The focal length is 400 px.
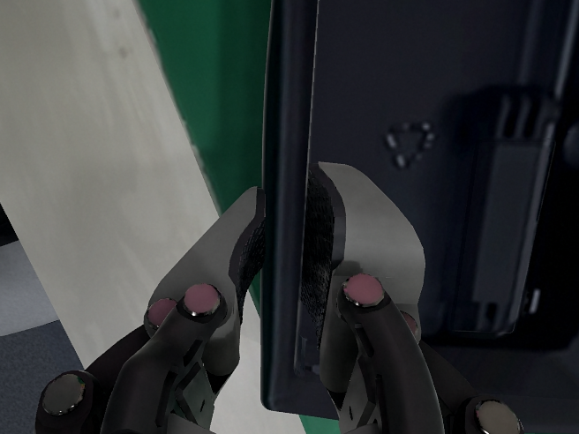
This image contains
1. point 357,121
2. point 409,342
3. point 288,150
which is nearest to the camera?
point 409,342

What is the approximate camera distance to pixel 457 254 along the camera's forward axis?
0.150m

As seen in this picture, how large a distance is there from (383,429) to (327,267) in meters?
0.043

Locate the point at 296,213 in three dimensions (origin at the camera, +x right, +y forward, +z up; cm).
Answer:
(0.2, 12.0, 0.1)

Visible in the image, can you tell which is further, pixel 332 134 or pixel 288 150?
pixel 332 134

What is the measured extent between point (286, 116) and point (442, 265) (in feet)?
0.272

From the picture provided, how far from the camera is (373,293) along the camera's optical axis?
0.257 feet

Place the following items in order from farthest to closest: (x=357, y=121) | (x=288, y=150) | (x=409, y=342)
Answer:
(x=357, y=121) → (x=288, y=150) → (x=409, y=342)

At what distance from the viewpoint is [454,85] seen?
5.40 inches

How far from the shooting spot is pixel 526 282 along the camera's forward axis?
15.1cm

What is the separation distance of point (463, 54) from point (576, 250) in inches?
3.06

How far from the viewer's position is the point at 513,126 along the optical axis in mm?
139

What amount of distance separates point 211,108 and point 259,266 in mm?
67

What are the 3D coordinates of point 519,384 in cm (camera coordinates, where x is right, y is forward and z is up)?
(7.7, 13.7, -5.6)

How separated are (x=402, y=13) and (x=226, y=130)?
0.072 m

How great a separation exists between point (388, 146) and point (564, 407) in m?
0.102

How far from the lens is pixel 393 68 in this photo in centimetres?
13.6

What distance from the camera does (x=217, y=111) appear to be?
0.499 feet

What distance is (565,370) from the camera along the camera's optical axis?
143 mm

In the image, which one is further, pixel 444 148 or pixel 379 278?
pixel 444 148

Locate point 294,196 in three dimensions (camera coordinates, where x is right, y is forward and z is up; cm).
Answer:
(0.1, 11.9, 0.6)

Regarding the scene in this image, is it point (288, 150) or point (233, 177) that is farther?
point (233, 177)

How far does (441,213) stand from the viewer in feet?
0.482
